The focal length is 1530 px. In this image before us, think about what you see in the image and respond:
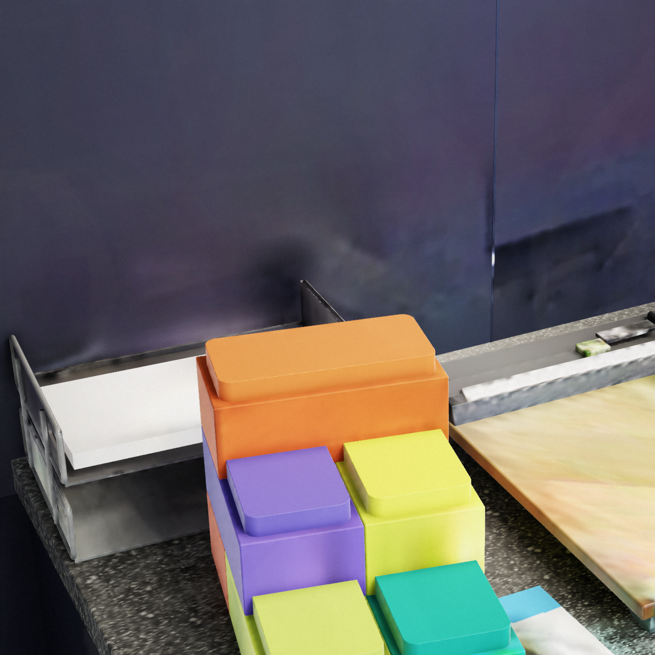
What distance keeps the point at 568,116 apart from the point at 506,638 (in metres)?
0.715

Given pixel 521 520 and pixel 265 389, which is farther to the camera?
pixel 521 520

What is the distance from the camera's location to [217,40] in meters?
1.459

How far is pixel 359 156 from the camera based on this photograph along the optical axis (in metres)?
1.576

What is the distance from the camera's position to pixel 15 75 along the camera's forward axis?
1.389 metres

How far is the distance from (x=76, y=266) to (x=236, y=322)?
0.621ft

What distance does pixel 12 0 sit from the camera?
1361mm

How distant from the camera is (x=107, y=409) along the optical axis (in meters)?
1.424

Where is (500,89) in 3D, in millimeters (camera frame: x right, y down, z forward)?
(183, -252, 1616)

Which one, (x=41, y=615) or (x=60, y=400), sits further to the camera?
(x=41, y=615)

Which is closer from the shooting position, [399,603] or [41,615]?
[399,603]

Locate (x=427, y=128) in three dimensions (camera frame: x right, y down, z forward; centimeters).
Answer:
(10.5, -20.8, 159.7)

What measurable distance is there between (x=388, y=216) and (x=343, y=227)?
0.175 ft

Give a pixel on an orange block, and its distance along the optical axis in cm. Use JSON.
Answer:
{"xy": [261, 413], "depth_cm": 122.5}

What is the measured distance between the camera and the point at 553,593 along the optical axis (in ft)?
4.312

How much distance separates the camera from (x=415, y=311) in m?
1.683

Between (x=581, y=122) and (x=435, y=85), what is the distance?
19.4cm

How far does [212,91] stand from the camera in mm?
1477

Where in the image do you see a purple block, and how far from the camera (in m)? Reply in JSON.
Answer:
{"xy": [286, 535], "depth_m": 1.166}
